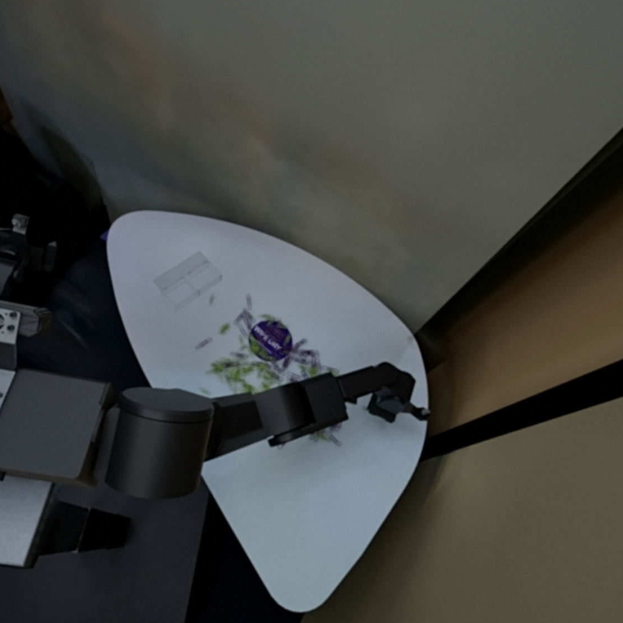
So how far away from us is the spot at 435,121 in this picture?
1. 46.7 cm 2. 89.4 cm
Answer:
2. 89.4 cm
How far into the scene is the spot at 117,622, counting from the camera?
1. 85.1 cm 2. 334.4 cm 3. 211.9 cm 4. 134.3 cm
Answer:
4. 134.3 cm
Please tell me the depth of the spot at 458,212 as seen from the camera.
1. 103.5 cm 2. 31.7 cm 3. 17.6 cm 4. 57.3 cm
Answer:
1. 103.5 cm
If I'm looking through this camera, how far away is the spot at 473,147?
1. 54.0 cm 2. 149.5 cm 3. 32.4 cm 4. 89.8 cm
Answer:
4. 89.8 cm
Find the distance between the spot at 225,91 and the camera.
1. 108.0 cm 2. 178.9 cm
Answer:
1. 108.0 cm
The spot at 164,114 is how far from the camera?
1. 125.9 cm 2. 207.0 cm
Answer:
1. 125.9 cm
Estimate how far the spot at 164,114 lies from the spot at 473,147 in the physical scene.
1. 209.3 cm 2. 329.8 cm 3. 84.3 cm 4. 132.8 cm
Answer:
3. 84.3 cm
